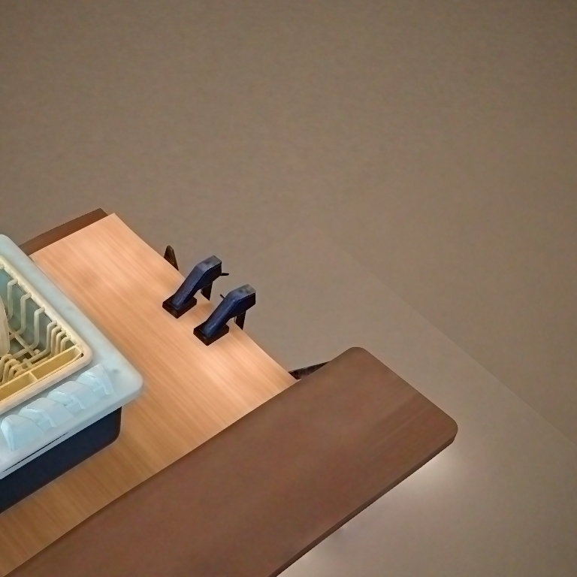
Relative to the camera, is the blue clamp at (233,299) farther off than the yellow dish rack at (26,390)? Yes
I'd like the distance from the camera to the point at (317,443). I need it in millimeters. 1086
Checking: how far is the point at (30,383) from my camera right now in millimeters? 1119
What is the depth value of the point at (55,311) in millimeters? 1160
Depth estimate for the point at (141,502), please. I need it in millimeters. 1019
Depth of the point at (277,472) from the viewer in millimeters? 1059
